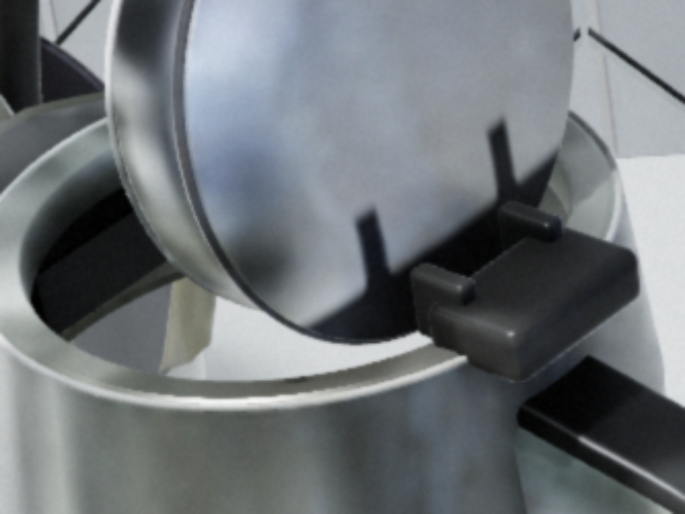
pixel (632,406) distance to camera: 1.22m
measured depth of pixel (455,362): 1.21m
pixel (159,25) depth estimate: 1.19m
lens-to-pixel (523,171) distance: 1.25m
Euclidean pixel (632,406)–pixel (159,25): 0.12m
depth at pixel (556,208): 1.31m
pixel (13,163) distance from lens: 1.31m
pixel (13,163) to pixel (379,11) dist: 0.13m
